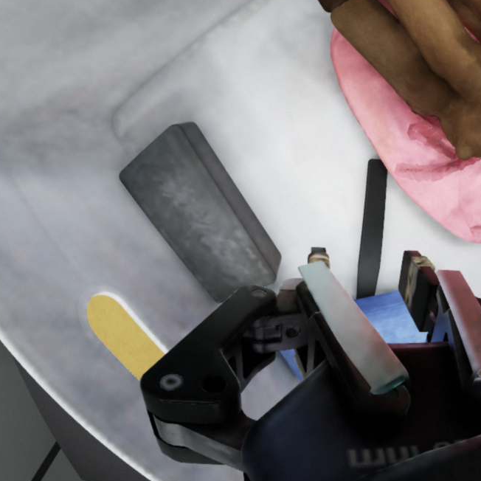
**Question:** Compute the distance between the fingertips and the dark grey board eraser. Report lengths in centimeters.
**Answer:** 9.6 centimeters

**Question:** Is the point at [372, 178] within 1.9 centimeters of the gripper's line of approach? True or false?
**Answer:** false

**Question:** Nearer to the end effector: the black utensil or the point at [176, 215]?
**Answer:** the black utensil

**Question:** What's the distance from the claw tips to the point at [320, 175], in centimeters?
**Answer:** 8.1 centimeters

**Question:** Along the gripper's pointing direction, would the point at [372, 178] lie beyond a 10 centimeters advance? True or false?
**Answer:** false

